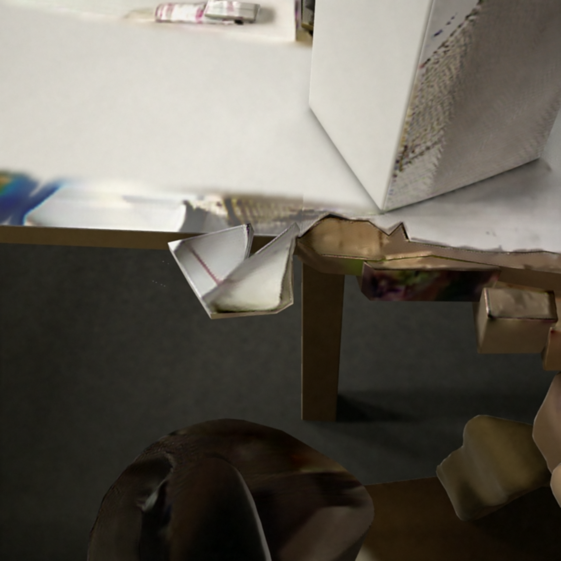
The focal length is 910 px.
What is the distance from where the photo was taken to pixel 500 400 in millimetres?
1347

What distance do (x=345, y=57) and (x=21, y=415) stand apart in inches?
37.39

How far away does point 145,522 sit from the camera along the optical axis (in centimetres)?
70.4

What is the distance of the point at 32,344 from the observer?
1423 millimetres

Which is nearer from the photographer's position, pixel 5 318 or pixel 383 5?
pixel 383 5

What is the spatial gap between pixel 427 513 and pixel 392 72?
0.47m

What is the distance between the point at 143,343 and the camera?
142.1cm

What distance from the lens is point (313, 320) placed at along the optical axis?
3.716ft

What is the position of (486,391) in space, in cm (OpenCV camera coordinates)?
(30.6, 16.5, 135.7)

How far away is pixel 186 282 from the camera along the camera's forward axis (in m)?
1.49

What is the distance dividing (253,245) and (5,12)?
311 millimetres

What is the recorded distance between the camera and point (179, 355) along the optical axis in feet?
4.61

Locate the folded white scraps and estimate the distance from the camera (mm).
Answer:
[214, 277], 546 mm

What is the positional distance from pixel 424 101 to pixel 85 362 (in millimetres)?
990

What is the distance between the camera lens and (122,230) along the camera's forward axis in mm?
581

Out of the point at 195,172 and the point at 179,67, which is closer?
the point at 195,172

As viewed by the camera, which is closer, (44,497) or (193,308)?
(44,497)

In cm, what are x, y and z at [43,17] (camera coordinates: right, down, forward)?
(-18.7, -20.7, 71.9)
